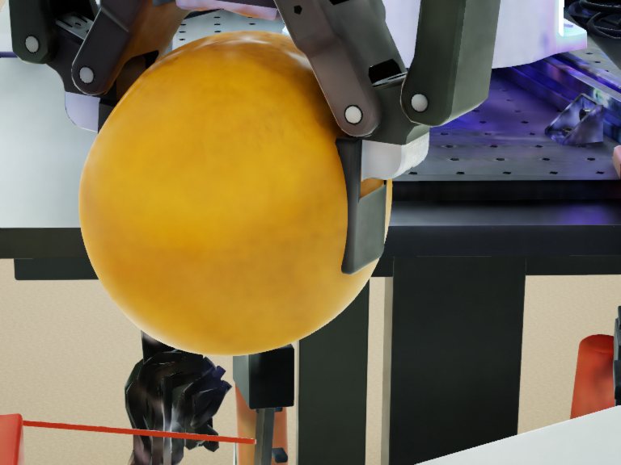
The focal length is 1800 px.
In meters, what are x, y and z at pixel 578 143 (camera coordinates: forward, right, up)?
(1.042, 0.155, 0.052)

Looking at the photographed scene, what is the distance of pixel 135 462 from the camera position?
110.6cm

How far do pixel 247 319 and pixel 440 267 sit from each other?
558 millimetres

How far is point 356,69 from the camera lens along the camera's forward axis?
45.8 centimetres

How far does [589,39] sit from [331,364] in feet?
2.773

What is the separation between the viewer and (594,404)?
3.382 ft

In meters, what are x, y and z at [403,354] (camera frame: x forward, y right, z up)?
(1.037, 0.054, -0.070)

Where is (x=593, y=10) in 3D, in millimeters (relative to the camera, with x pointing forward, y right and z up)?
(1383, 217, 170)

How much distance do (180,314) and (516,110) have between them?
26.25 inches

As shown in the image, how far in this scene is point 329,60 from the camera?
45.9 cm

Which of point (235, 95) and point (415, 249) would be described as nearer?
point (235, 95)

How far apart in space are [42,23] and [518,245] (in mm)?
485

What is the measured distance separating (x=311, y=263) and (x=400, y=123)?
0.141ft

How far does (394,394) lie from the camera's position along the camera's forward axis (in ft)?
3.430

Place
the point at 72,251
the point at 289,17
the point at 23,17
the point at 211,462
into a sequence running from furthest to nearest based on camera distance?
the point at 211,462 > the point at 72,251 > the point at 23,17 > the point at 289,17

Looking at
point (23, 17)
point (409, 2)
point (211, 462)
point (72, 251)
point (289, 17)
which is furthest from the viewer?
point (211, 462)

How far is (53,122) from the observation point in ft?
3.675

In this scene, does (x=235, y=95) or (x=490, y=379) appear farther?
(x=490, y=379)

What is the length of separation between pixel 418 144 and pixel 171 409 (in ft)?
2.111

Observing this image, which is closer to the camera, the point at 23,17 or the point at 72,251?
the point at 23,17

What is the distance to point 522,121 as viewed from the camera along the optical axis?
1.086m

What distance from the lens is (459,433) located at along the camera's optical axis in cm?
105.6

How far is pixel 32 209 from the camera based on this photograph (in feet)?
3.137
